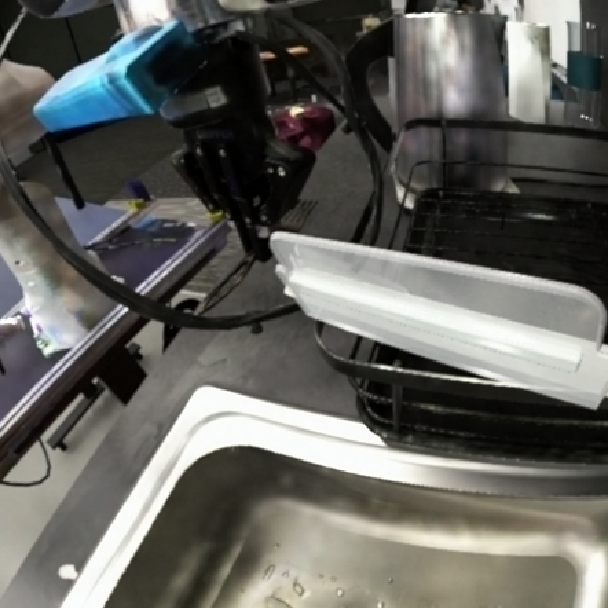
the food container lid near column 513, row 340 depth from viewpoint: 0.05 meters.
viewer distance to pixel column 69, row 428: 1.22 meters.
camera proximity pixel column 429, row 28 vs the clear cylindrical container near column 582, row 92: Pixel column 429, row 28.
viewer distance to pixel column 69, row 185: 0.86 meters.
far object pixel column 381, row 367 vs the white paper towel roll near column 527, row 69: The white paper towel roll near column 527, row 69.
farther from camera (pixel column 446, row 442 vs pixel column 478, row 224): Pixel column 478, row 224.
